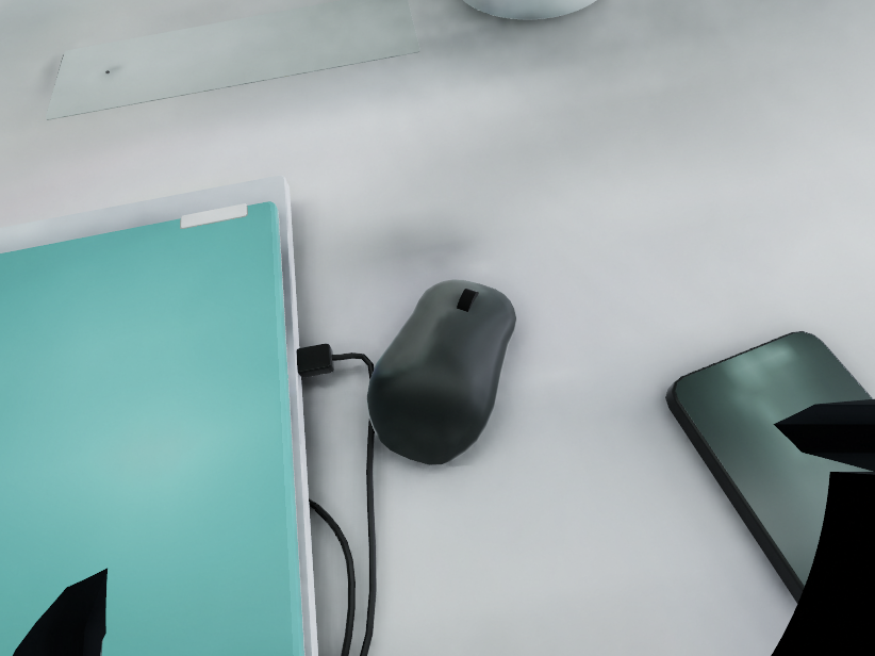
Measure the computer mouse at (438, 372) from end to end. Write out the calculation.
Real size ≈ 9.5 cm
Edges: (410, 459), (469, 281)
Apparent size = sqrt((469 - 410)^2 + (459 - 281)^2) = 188 px
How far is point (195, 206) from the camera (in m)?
0.287
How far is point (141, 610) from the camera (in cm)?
18.9
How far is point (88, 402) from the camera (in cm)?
22.9
